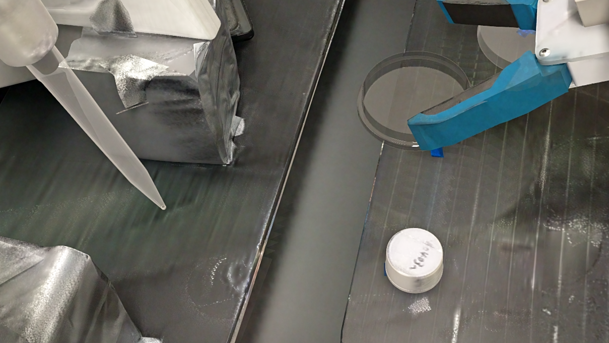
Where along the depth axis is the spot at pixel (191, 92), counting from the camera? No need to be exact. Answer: 21 inches
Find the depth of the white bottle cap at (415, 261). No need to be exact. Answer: 21 inches
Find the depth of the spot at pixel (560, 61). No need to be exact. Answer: 20 inches
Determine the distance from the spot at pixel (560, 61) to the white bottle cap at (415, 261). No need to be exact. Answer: 6 inches
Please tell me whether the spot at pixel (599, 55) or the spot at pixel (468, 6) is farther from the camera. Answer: the spot at pixel (468, 6)
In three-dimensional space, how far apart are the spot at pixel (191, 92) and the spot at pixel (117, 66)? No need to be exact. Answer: 2 inches
